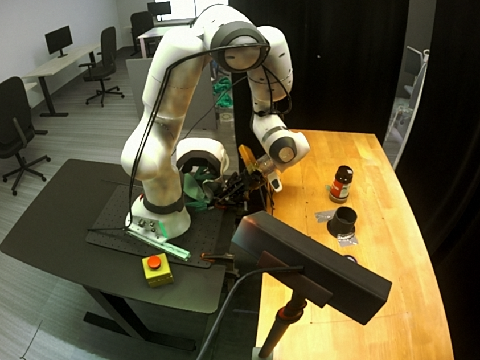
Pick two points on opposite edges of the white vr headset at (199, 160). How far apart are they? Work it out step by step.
Actual size ~ 22.7 cm
Edges: (196, 199), (202, 138)
Size in the image = sqrt((202 - 196)**2 + (199 - 138)**2) = 61 px
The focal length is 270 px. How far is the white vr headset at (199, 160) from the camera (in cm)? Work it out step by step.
Distance = focal length * actual size / size in the image = 270 * 22.7 / 61 = 100.5 cm
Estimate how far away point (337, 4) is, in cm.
101.8
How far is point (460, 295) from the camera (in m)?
0.614
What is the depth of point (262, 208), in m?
1.915
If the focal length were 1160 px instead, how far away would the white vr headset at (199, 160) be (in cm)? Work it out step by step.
Distance = focal length * actual size / size in the image = 1160 * 22.7 / 61 = 431.7 cm
